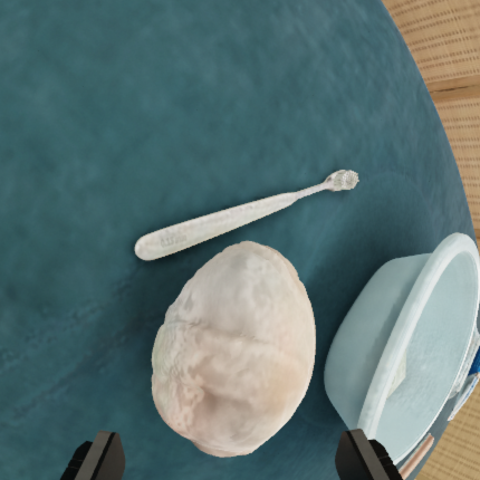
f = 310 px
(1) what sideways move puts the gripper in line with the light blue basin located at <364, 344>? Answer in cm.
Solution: From here, 11.0 cm to the right.
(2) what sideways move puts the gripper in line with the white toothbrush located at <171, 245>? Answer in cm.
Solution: From here, 3.3 cm to the left.
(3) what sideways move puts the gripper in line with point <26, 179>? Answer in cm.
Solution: From here, 10.5 cm to the left.
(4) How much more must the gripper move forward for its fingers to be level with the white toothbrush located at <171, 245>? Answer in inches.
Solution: 3.2 in from the fingertips.
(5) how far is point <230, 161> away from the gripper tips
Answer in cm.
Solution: approx 16.0 cm
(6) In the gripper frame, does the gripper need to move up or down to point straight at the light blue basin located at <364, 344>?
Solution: The gripper should go down.
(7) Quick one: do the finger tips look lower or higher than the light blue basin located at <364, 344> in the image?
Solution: The finger tips are lower in the image.
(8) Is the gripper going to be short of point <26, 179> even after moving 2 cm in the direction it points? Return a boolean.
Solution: True
